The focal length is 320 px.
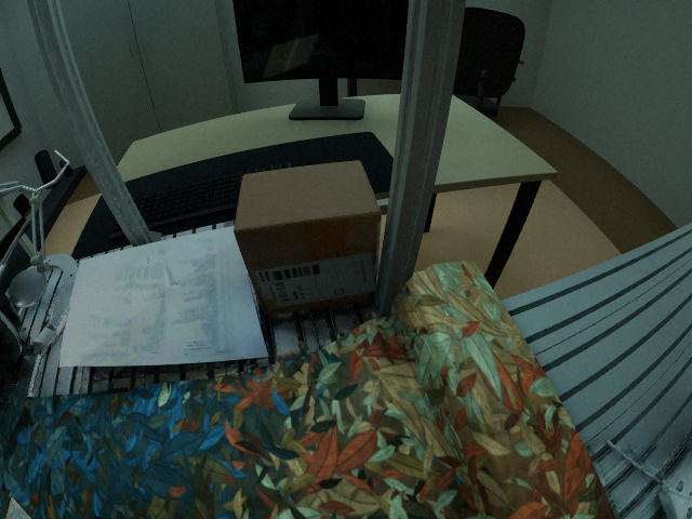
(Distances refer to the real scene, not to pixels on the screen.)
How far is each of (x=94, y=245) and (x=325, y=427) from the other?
0.632 metres

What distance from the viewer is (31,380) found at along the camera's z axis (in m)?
0.297

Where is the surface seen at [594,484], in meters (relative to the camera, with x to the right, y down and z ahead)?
(0.231, 0.210, 0.177)

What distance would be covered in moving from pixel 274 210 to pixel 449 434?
28.7 centimetres

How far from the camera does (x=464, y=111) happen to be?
0.991 m

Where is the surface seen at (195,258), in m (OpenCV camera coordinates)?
(-0.209, -0.001, 0.407)

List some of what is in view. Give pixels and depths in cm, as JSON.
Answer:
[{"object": "white paper", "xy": [172, 304], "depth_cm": 36.0}, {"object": "cardboard box", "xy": [303, 251], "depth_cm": 33.0}]

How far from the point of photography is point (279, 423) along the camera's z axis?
12.09 inches

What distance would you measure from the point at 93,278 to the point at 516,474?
588 millimetres

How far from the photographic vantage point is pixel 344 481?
0.865ft

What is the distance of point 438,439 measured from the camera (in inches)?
11.32

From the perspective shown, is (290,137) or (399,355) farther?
(290,137)

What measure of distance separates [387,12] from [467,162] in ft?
1.607

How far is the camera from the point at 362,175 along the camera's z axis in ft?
1.168

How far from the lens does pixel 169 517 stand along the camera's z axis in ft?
0.722

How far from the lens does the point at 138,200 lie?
0.628m

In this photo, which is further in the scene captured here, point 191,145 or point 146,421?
point 191,145

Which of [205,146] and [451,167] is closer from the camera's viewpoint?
[451,167]
